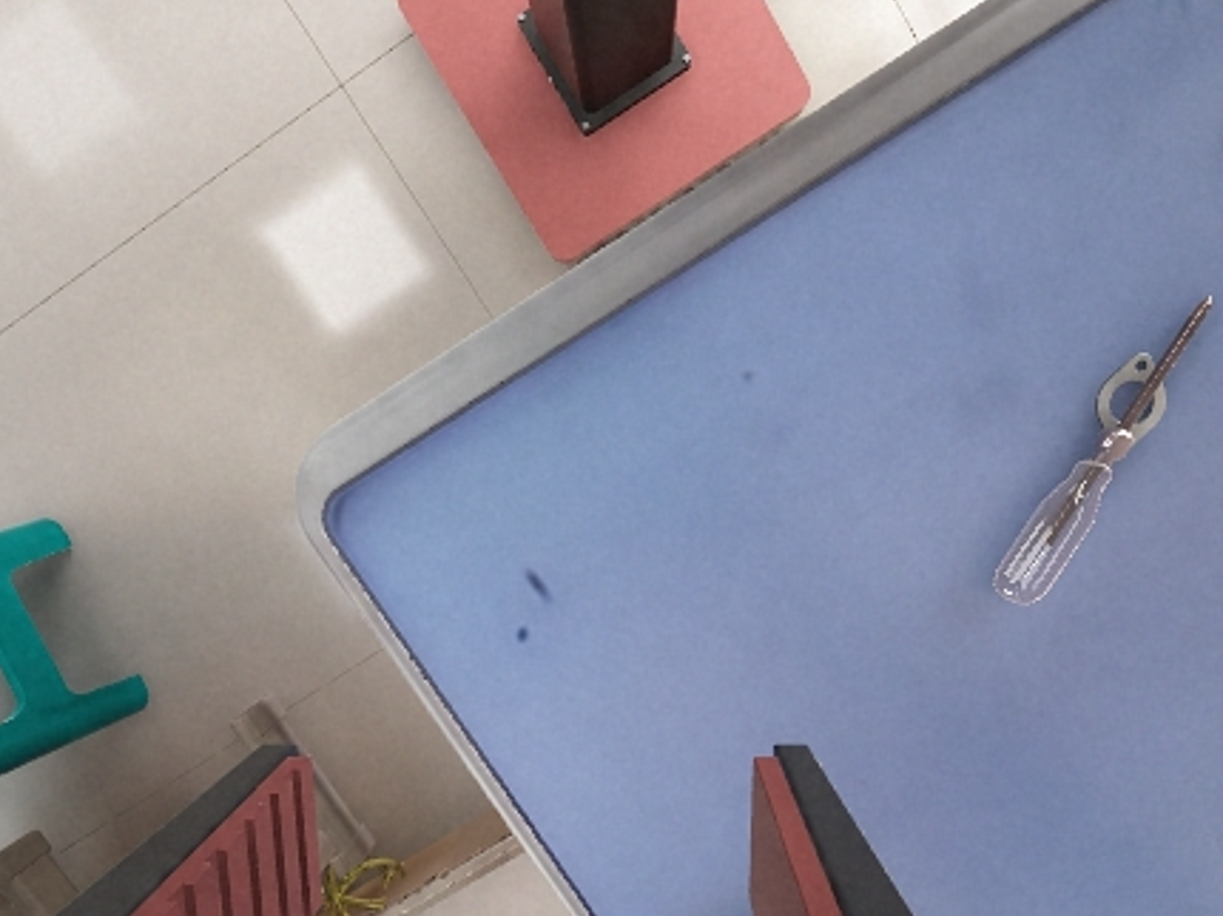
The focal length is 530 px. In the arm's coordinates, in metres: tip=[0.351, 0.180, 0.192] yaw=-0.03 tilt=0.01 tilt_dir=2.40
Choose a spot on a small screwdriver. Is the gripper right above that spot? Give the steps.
Small screwdriver: at (1039, 570)
Where the gripper would land: (596, 581)
Gap right in the image ≈ 0.134 m
Gap up in the image ≈ 0.009 m
Image right, in the arm's axes = (cos(yaw), sin(yaw)) = (cos(-0.03), sin(-0.03)) = (1.000, -0.030)
Image up, in the arm's axes = (-sin(yaw), cos(yaw)) = (0.030, 1.000)
Move = gap right × image right + gap up × image up = 0.134 × (1.000, -0.030) + 0.009 × (0.030, 1.000) = (0.134, 0.005) m
Target = tip + move = (0.351, 0.180) + (0.134, 0.005) = (0.485, 0.185) m
Length of the move = √(0.134² + 0.005²) = 0.134 m
Lined up (within 0.02 m)? 0.134 ≥ 0.02, so no
